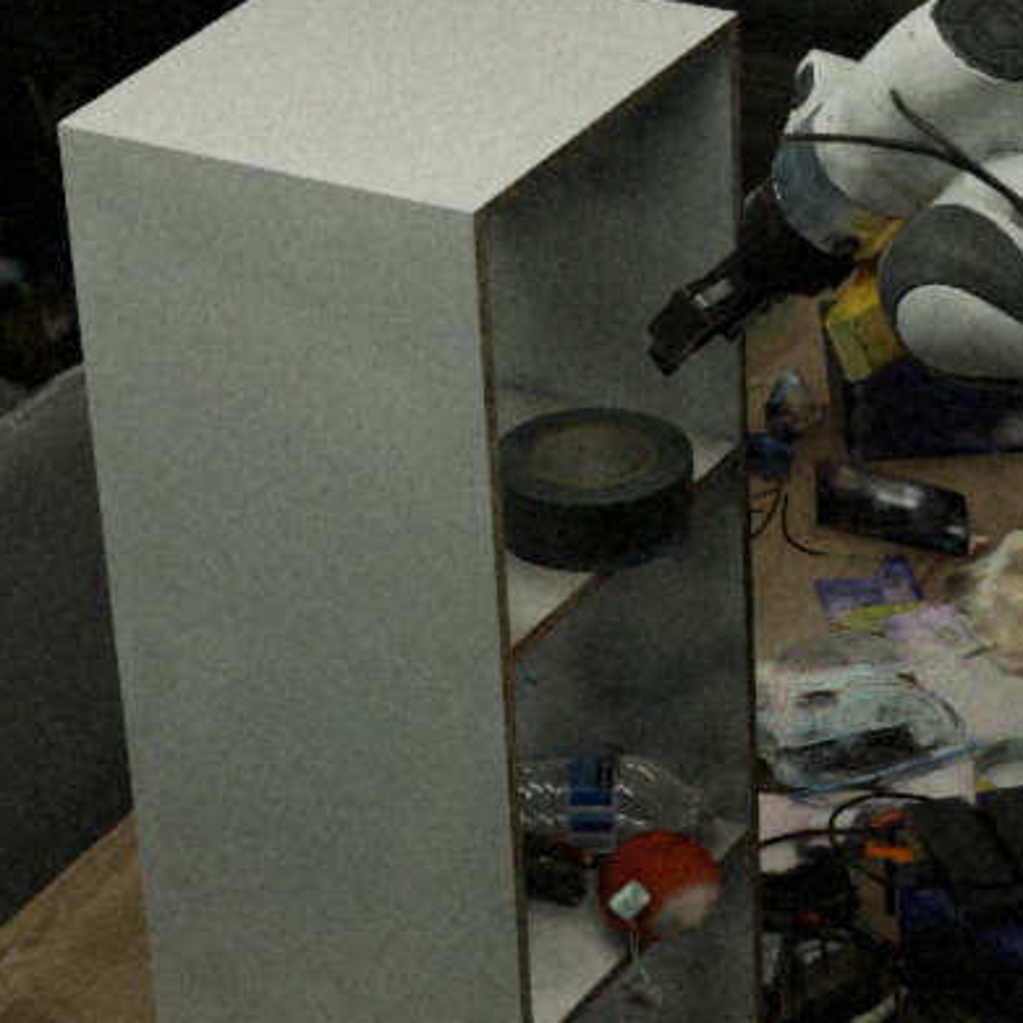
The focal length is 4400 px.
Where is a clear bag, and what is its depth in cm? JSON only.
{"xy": [841, 652], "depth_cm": 379.5}
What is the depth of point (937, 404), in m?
4.054
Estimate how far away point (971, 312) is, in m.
2.400
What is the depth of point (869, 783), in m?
3.623
